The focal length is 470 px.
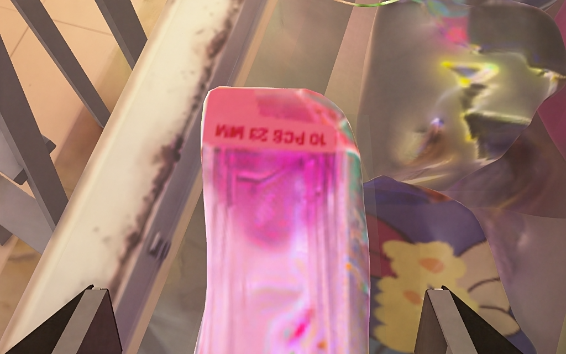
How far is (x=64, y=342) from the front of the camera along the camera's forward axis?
117 millimetres

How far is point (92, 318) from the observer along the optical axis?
0.406 feet

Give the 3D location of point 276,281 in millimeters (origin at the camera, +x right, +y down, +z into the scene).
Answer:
(-2, 36, 162)

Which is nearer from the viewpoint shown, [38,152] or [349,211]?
[349,211]

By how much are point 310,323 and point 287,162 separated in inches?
2.29

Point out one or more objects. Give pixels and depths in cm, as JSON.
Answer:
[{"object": "pink packet", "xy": [272, 270], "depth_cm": 16.3}]

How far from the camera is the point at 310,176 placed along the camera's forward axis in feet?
0.571

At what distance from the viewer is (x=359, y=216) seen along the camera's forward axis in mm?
169

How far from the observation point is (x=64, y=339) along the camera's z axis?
117 millimetres

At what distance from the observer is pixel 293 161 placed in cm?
17.7

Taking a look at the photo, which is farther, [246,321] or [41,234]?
[41,234]

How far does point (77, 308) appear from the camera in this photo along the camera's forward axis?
127mm

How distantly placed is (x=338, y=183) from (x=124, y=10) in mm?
543

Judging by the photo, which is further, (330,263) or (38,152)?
(38,152)

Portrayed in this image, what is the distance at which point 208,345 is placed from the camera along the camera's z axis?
156 mm

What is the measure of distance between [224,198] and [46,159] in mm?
543

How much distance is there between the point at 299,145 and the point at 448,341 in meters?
0.088

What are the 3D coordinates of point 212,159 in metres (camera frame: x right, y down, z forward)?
(-0.027, -0.007, 0.180)
